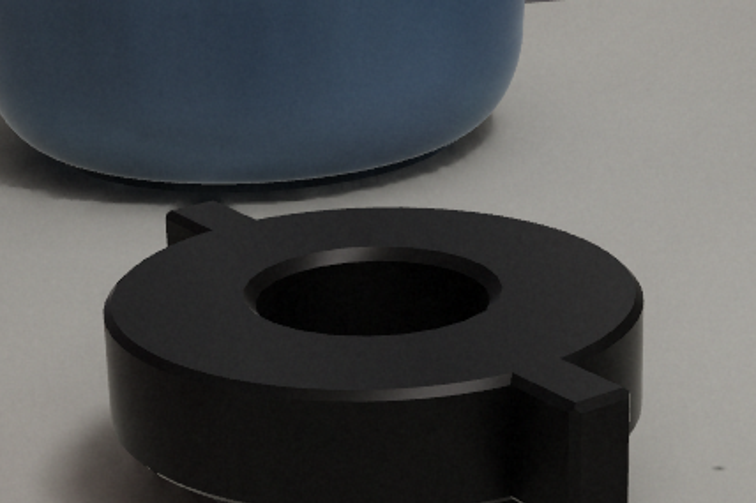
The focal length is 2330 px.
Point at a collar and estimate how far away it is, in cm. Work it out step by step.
Location: (502, 336)
Endpoints: (107, 371), (642, 386)
Size in the image = sqrt((642 - 107)^2 + (386 - 371)^2) = 535 px
Actual size ≈ 6.5 cm
Depth = focal length * actual size / size in the image = 2330 * 6.5 / 535 = 28.3 cm
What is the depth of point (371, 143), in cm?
41.6
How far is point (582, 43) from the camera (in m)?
0.517
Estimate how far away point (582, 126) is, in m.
0.456
